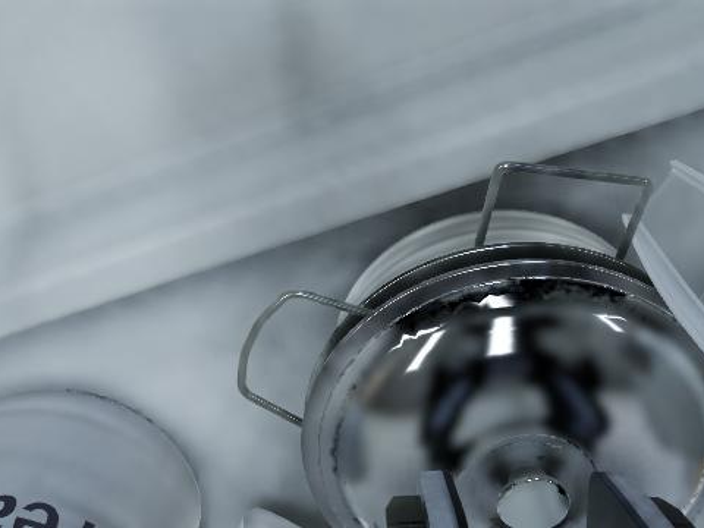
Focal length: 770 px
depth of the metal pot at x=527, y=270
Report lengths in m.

0.156 meters.

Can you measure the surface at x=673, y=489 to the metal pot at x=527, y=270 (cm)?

6.2 centimeters.

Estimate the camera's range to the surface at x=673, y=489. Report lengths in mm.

172 millimeters.

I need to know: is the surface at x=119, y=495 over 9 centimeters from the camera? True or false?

True.

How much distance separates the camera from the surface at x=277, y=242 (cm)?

17.1 centimeters.

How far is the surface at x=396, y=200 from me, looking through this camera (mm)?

164 millimeters.

